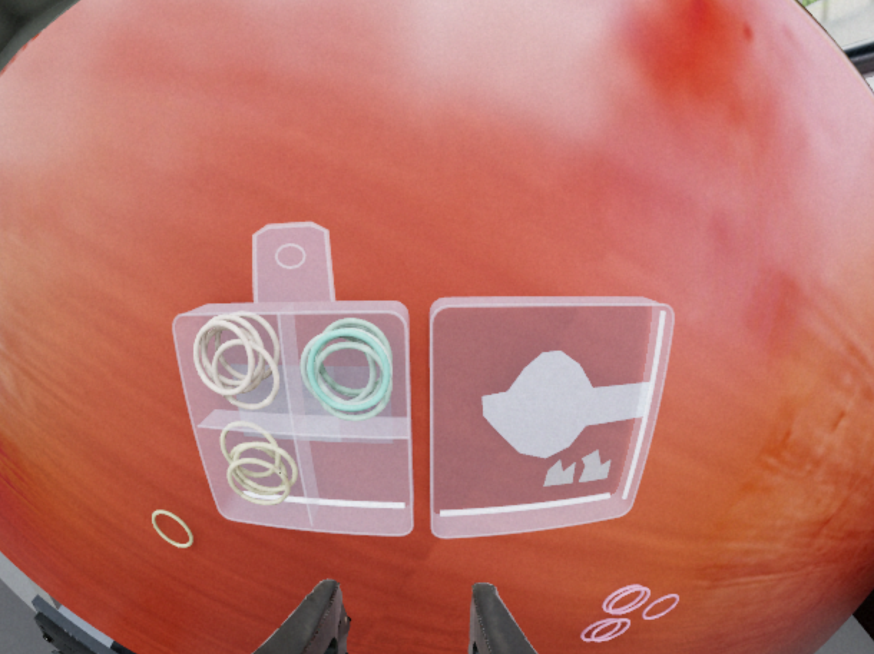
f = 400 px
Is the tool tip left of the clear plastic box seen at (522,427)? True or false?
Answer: true
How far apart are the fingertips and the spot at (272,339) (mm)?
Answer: roughly 75 mm
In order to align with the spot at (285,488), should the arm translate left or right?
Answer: left
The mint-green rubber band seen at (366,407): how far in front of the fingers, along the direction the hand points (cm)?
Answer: roughly 2.4 cm
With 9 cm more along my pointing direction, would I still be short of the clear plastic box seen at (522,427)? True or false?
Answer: false
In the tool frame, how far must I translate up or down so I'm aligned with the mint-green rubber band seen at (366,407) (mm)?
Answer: up 42 mm
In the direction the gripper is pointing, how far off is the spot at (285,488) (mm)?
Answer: roughly 31 mm
